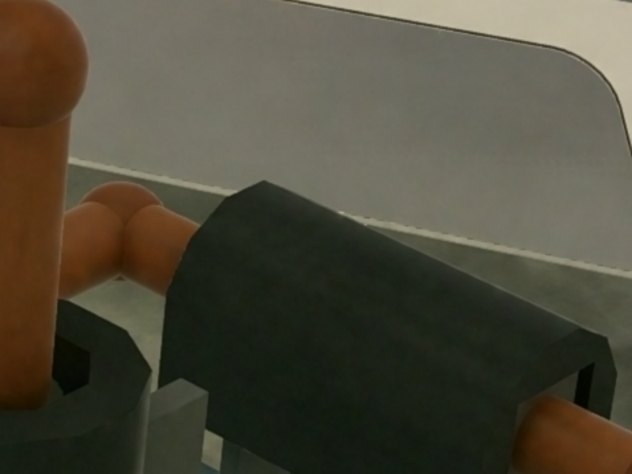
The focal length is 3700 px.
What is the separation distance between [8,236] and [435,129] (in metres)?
0.257

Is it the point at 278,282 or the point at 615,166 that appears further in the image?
the point at 615,166

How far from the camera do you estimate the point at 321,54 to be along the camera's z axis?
0.767m

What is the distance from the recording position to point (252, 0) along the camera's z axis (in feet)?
2.513

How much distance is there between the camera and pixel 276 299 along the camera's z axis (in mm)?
687

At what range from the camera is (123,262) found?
0.722 m

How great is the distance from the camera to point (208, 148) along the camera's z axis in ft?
2.622

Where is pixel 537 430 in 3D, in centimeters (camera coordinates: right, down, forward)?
(4.0, 3.5, 66.9)

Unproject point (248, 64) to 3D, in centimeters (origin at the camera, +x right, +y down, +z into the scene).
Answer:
(-1.4, -3.6, 77.8)

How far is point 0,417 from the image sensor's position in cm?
52.4

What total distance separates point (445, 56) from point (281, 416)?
0.325ft

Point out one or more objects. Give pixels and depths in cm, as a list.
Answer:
- black curved shell (281, 314): 68.6 cm

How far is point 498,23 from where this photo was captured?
2.931 feet

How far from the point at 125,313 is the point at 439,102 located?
12.0cm

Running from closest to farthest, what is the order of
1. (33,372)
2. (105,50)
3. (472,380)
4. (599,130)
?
1. (33,372)
2. (472,380)
3. (599,130)
4. (105,50)

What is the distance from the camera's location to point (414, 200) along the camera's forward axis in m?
0.781

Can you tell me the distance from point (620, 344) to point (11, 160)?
1.199 ft

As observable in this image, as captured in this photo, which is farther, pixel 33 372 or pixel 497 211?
pixel 497 211
